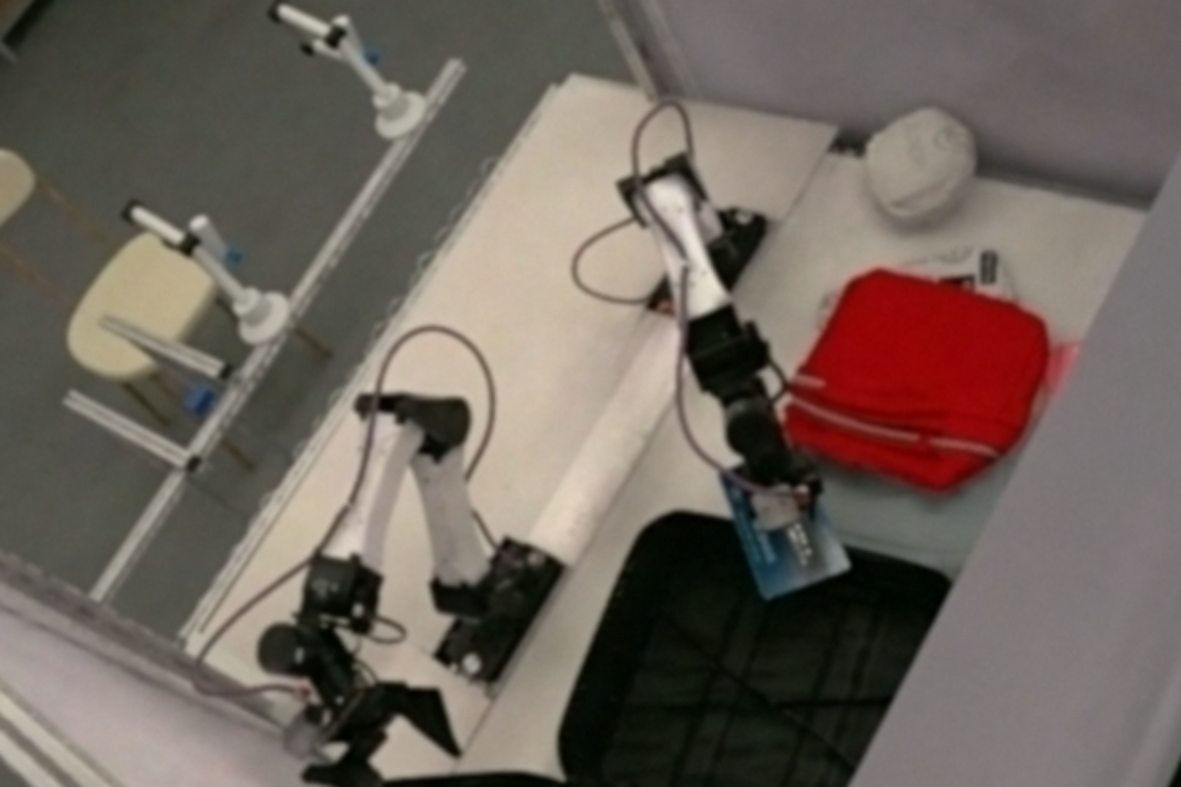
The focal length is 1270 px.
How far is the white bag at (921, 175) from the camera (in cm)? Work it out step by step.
Physical span: about 16.5 cm
Edges: (921, 108), (921, 221)
Apparent span = 221 - 108 = 113 px
Distance from the camera = focal length * physical span / apparent span = 1270 * 16.5 / 113 = 185.4 cm
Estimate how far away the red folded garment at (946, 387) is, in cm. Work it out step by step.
Physical span: about 29.1 cm
Edges: (813, 345), (1030, 414)
Apparent span = sqrt((1030 - 813)^2 + (414 - 345)^2) = 228 px
Distance from the camera = focal length * physical span / apparent span = 1270 * 29.1 / 228 = 162.1 cm
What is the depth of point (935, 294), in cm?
169.7
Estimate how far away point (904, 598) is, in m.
1.532
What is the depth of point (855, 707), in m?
1.507
